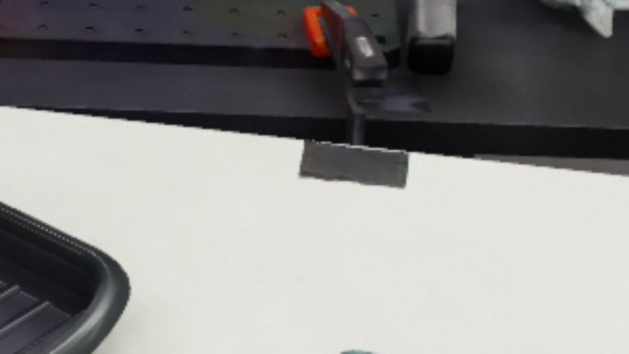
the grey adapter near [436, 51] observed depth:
1.34m
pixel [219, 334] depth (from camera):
1.07m
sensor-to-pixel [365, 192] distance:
1.17m
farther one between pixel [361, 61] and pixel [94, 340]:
Pixel [361, 61]
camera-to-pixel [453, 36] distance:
1.34m
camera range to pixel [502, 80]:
1.36m
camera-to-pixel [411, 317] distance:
1.09m
